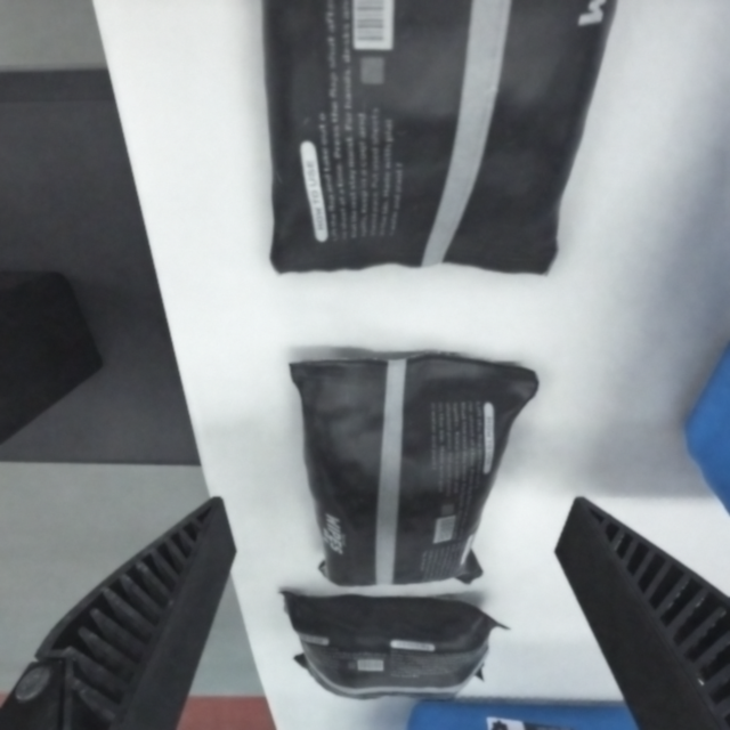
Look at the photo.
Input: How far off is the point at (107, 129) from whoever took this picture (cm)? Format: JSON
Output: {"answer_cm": 39.6}
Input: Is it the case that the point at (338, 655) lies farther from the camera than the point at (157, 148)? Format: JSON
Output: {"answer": true}
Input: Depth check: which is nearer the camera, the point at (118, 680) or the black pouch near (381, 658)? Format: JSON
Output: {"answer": "point at (118, 680)"}
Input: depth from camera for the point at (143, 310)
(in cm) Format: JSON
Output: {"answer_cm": 50.0}
